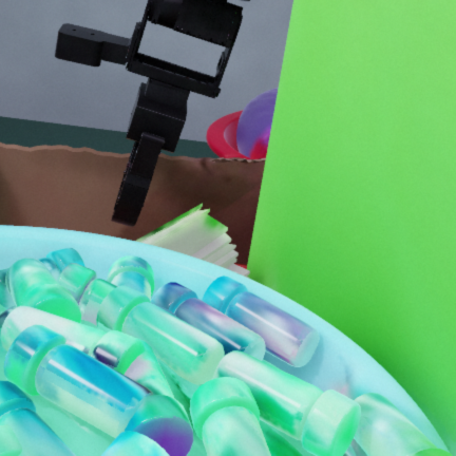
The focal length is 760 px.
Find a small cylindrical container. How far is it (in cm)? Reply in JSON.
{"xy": [219, 428], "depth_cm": 23.2}
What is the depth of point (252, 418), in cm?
23.6
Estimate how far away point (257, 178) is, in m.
0.997
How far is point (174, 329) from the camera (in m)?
0.275
